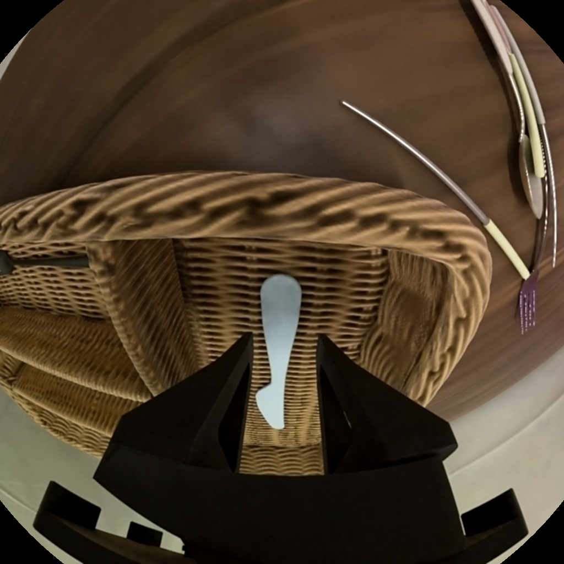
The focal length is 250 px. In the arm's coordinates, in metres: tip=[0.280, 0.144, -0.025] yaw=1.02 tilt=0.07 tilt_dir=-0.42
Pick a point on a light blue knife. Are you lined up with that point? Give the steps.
Light blue knife: pixel (275, 304)
Going straight down, the gripper lands at: (285, 316)
Gap right in the image ≈ -0.005 m
Gap up in the image ≈ 0.008 m
Image right, in the arm's axes = (cos(yaw), sin(yaw)) = (cos(1.02), sin(1.02)) = (0.523, 0.852)
Image up, in the arm's axes = (-sin(yaw), cos(yaw)) = (-0.852, 0.523)
Move = gap right × image right + gap up × image up = -0.005 × (0.523, 0.852) + 0.008 × (-0.852, 0.523) = (-0.009, 0.000) m
Target = tip + move = (0.280, 0.144) + (-0.009, 0.000) = (0.271, 0.144) m
Distance to move = √((-0.009)² + 0.000²) = 0.009 m
Lined up (within 0.02 m)? 0.009 < 0.02, so yes
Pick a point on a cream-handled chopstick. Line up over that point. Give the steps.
Cream-handled chopstick: pixel (498, 234)
Going straight down, the gripper lands at: (285, 316)
Gap right in the image ≈ 0.131 m
Gap up in the image ≈ 0.056 m
Image right, in the arm's axes = (cos(yaw), sin(yaw)) = (cos(1.02), sin(1.02)) = (0.523, 0.852)
Image up, in the arm's axes = (-sin(yaw), cos(yaw)) = (-0.852, 0.523)
Move = gap right × image right + gap up × image up = 0.131 × (0.523, 0.852) + 0.056 × (-0.852, 0.523) = (0.021, 0.141) m
Target = tip + move = (0.280, 0.144) + (0.021, 0.141) = (0.301, 0.285) m
Distance to move = √(0.021² + 0.141²) = 0.143 m
Already lined up (within 0.02 m)? 0.143 ≥ 0.02, so no
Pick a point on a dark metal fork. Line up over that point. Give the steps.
Dark metal fork: pixel (5, 258)
Going straight down, the gripper lands at: (285, 316)
Gap right in the image ≈ -0.244 m
Gap up in the image ≈ 0.038 m
Image right, in the arm's axes = (cos(yaw), sin(yaw)) = (cos(1.02), sin(1.02)) = (0.523, 0.852)
Image up, in the arm's axes = (-sin(yaw), cos(yaw)) = (-0.852, 0.523)
Move = gap right × image right + gap up × image up = -0.244 × (0.523, 0.852) + 0.038 × (-0.852, 0.523) = (-0.160, -0.188) m
Target = tip + move = (0.280, 0.144) + (-0.160, -0.188) = (0.120, -0.044) m
Distance to move = √((-0.160)² + (-0.188)²) = 0.247 m
Already lined up (within 0.02 m)? 0.247 ≥ 0.02, so no
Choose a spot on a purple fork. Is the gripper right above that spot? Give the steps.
Purple fork: pixel (530, 282)
Going straight down, the gripper lands at: (285, 316)
Gap right in the image ≈ 0.206 m
Gap up in the image ≈ 0.020 m
Image right, in the arm's axes = (cos(yaw), sin(yaw)) = (cos(1.02), sin(1.02)) = (0.523, 0.852)
Image up, in the arm's axes = (-sin(yaw), cos(yaw)) = (-0.852, 0.523)
Move = gap right × image right + gap up × image up = 0.206 × (0.523, 0.852) + 0.020 × (-0.852, 0.523) = (0.091, 0.186) m
Target = tip + move = (0.280, 0.144) + (0.091, 0.186) = (0.371, 0.330) m
Distance to move = √(0.091² + 0.186²) = 0.207 m
Lined up (within 0.02 m)? 0.207 ≥ 0.02, so no
